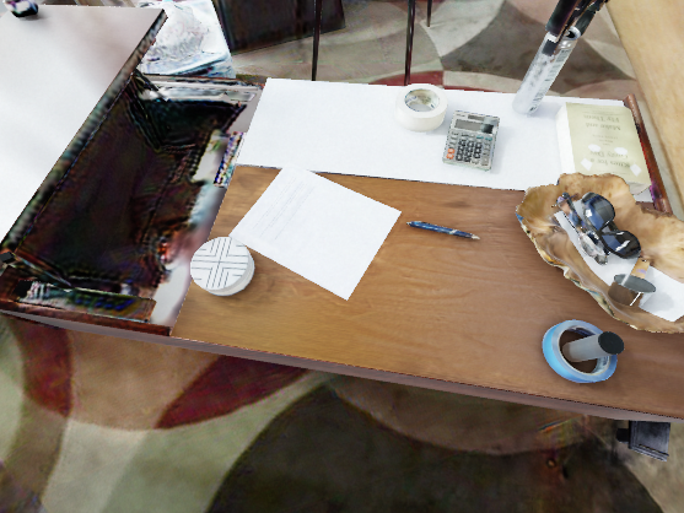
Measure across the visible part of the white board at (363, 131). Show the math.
Actual span ≈ 70.3 cm
Edge pixels: (250, 125), (558, 144)
Span in pixels = √((558 - 250)² + (144 - 125)²) = 309 px
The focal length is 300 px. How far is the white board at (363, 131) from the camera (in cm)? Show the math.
Depth = focal length · actual span / span in pixels = 300 · 70.3 / 309 = 68.3 cm
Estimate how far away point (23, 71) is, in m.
0.597
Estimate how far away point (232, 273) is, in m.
0.520
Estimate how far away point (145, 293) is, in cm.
75.4
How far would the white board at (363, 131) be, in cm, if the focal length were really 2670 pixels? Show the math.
Depth = focal length · actual span / span in pixels = 2670 · 70.3 / 309 = 607.4 cm
